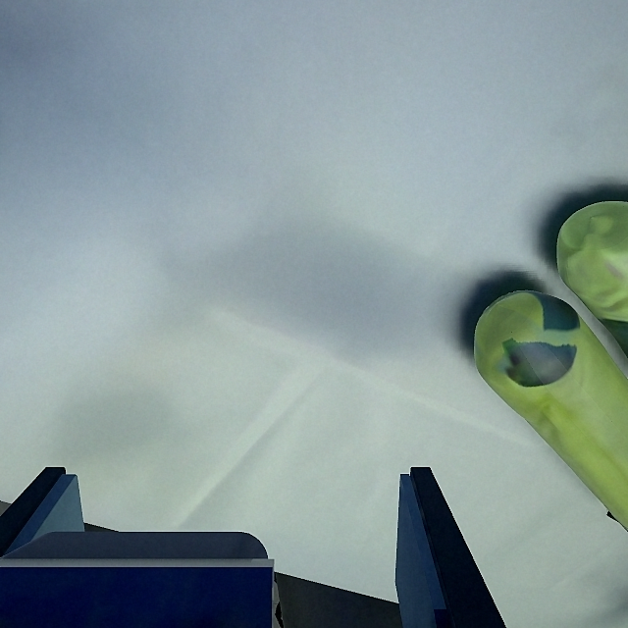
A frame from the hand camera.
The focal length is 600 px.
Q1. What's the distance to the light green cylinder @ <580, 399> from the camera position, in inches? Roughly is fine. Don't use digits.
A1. Eleven inches.

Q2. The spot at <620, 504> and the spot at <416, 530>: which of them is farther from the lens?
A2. The spot at <620, 504>.

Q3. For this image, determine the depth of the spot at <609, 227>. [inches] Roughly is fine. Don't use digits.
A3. Ten inches.

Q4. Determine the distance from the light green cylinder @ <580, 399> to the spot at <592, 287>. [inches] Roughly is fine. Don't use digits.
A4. Two inches.

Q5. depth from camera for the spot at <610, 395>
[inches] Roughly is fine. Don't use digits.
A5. Eleven inches.

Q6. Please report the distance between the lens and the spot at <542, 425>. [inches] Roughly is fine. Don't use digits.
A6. Eleven inches.

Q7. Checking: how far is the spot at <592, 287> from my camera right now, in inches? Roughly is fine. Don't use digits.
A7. Ten inches.

